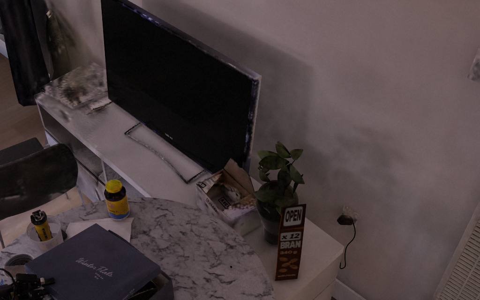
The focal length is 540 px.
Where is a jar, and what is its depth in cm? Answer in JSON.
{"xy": [118, 201], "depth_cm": 198.7}
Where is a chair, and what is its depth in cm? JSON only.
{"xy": [43, 175], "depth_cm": 234.2}
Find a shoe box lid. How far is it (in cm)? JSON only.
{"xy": [88, 253], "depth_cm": 169.6}
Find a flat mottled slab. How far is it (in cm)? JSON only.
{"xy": [79, 79], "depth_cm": 291.3}
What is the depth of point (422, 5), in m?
1.600
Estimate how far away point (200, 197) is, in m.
2.232
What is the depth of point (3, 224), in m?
2.974
